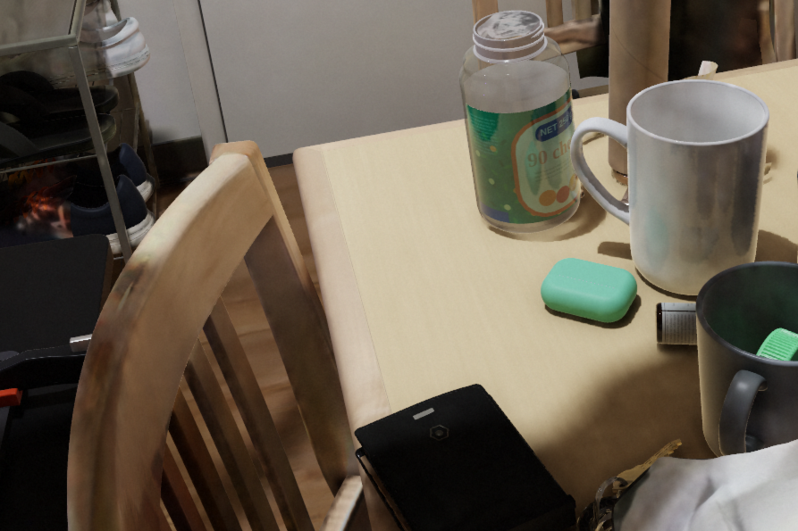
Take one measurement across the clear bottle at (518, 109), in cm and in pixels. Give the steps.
Physical size ≈ 16.3 cm
Edges: (504, 11), (536, 232)
Size in the image = sqrt((536 - 504)^2 + (232 - 11)^2) = 223 px
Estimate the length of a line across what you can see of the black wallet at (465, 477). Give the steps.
Physical size ≈ 8.4 cm
Edges: (393, 519), (526, 442)
Size in the image = sqrt((526 - 393)^2 + (519 - 442)^2) = 154 px
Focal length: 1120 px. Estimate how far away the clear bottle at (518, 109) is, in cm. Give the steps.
Distance from the camera = focal length * physical size / size in the image = 1120 * 16.3 / 223 = 81.9 cm
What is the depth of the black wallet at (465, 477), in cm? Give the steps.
Distance from the camera = focal length * physical size / size in the image = 1120 * 8.4 / 154 = 61.1 cm
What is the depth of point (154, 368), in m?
0.627
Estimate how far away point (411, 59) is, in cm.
247.5
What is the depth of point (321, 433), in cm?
90.3
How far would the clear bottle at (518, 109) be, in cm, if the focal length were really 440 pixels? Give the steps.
Distance from the camera = focal length * physical size / size in the image = 440 * 16.3 / 223 = 32.2 cm
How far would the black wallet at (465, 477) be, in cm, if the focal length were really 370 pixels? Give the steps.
Distance from the camera = focal length * physical size / size in the image = 370 * 8.4 / 154 = 20.2 cm
